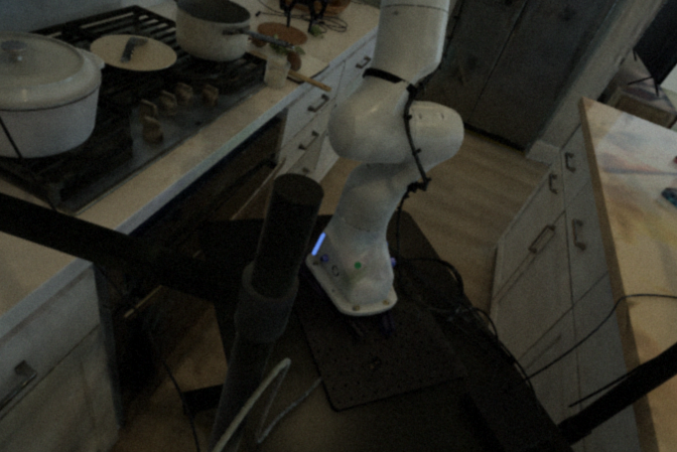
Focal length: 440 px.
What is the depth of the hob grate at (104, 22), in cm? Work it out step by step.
Real size ≈ 28.8 cm
Edges: (68, 25), (167, 18)
Size in pixels = √((167 - 68)² + (25 - 18)²) = 99 px
Distance from the camera = focal length × real size / size in pixels = 440 × 28.8 / 99 = 128.0 cm
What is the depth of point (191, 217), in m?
1.029
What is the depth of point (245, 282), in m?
0.342
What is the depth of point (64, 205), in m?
0.756
